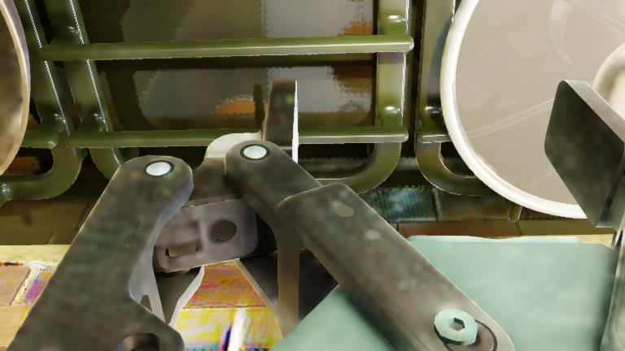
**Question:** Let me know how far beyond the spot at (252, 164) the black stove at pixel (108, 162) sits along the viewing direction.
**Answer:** Depth difference is 27.7 cm.

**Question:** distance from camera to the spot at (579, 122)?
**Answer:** 14.8 cm from the camera.

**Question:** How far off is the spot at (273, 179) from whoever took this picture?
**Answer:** The spot at (273, 179) sits about 11.1 cm away.

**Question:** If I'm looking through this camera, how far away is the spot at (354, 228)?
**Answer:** Looks like 9.2 cm.

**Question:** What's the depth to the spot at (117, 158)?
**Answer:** Depth: 39.3 cm.

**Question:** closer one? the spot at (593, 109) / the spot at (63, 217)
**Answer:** The spot at (593, 109) is closer to the camera.

